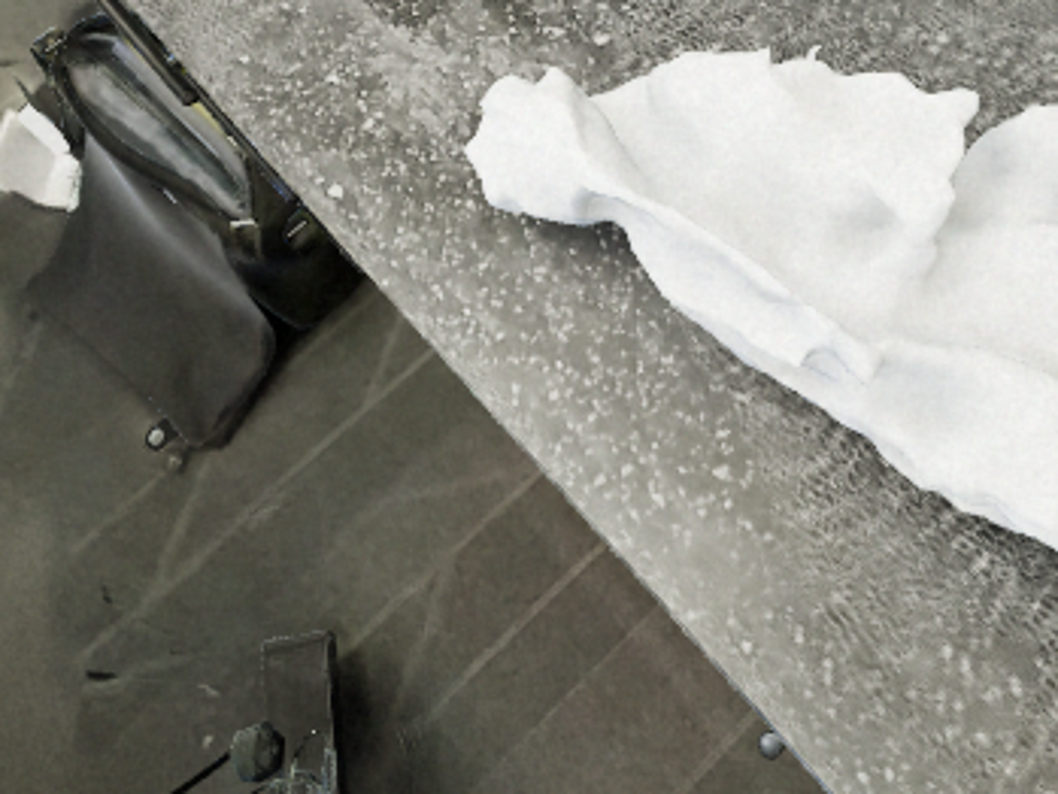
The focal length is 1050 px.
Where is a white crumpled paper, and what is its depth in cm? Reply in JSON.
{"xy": [792, 213], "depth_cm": 26.5}
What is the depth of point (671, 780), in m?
1.024
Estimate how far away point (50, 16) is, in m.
1.506
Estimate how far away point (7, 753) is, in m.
1.096
